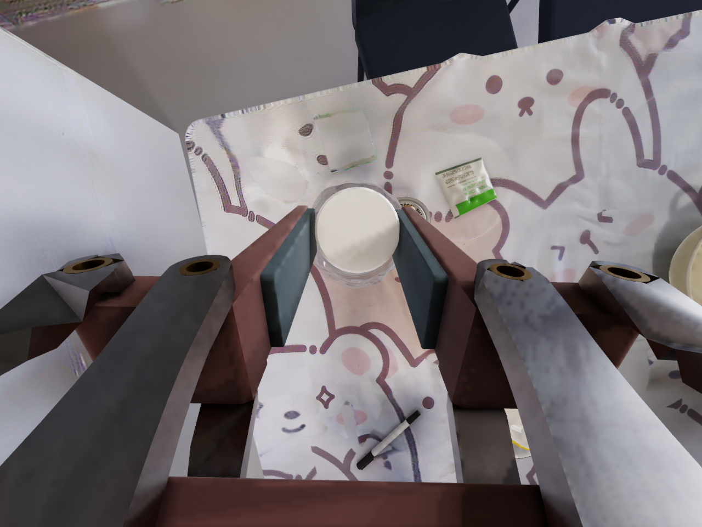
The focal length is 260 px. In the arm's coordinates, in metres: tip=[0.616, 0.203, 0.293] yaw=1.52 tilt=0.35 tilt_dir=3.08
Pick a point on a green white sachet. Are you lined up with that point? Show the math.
Green white sachet: pixel (471, 180)
Where the gripper would land: (353, 236)
Error right in the picture ≈ 0.170 m
Error up in the picture ≈ 0.084 m
Picture right, in the arm's axes = (cos(yaw), sin(yaw)) = (cos(1.52), sin(1.52)) = (0.051, 0.999)
Picture up, in the arm's axes = (-sin(yaw), cos(yaw)) = (-0.999, 0.051)
Move = error right · picture right + error up · picture up = 0.170 · (0.051, 0.999) + 0.084 · (-0.999, 0.051) = (-0.075, 0.174) m
Goal = tip + move = (0.616, 0.203) + (-0.075, 0.174) = (0.541, 0.377) m
Length of the move = √((-0.075)² + 0.174²) = 0.189 m
Lined up (within 0.02 m)? 0.189 ≥ 0.02, so no
